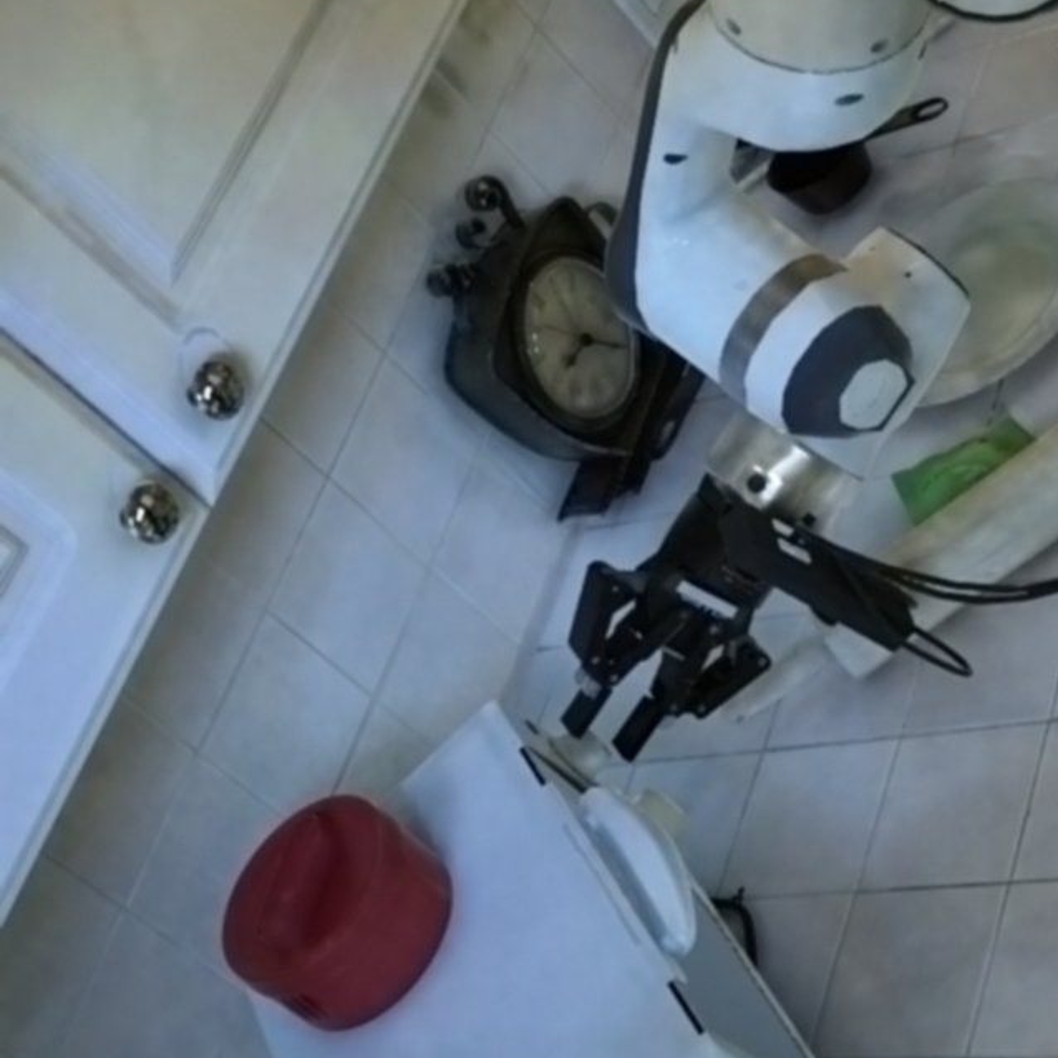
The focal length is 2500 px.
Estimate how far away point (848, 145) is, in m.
2.027
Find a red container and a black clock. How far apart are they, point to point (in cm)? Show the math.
Red container: pixel (294, 914), depth ≈ 136.4 cm
Black clock: pixel (521, 322), depth ≈ 183.4 cm
Difference in the image plane ≈ 34.9 cm
Depth difference = 183.4 − 136.4 = 47.0 cm
Straight-line distance = √(difference in the image plane² + depth difference²) = √(34.9² + 47.0²) = 58.5 cm
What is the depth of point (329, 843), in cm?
139.4
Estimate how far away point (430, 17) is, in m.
1.428
